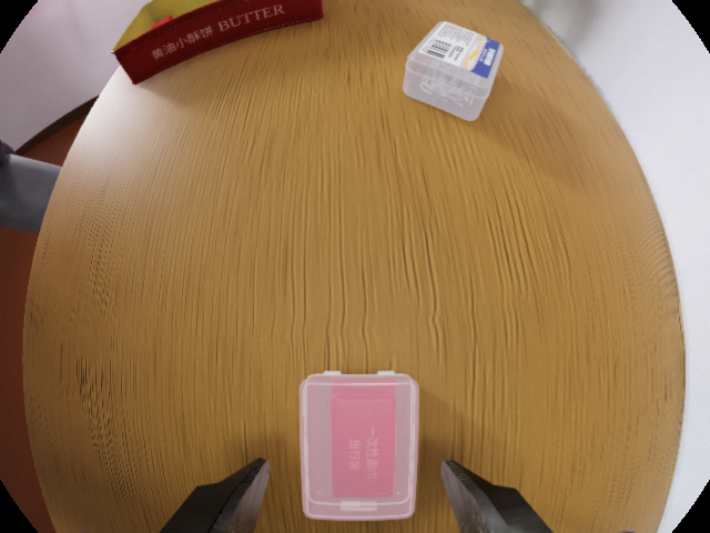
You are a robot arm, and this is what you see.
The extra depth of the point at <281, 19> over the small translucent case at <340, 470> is 11.5 cm.
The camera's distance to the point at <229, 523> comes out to 4.5 cm.
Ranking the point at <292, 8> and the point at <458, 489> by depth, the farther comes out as the point at <292, 8>.
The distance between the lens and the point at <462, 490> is 6.5 cm.
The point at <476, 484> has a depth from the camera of 6.4 cm.
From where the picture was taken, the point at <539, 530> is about 3.6 cm away.
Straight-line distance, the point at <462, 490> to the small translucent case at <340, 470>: 5.3 cm.
